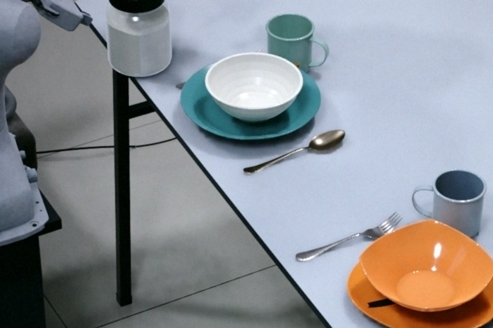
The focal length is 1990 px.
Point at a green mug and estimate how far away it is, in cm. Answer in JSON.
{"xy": [290, 43], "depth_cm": 356.0}
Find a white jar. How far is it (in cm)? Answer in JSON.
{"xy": [133, 53], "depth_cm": 355.8}
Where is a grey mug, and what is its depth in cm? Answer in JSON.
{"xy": [459, 191], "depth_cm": 329.8}
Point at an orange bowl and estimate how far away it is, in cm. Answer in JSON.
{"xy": [446, 263], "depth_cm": 317.4}
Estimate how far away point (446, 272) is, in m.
3.17
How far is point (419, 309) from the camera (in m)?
3.04
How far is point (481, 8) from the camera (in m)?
3.80
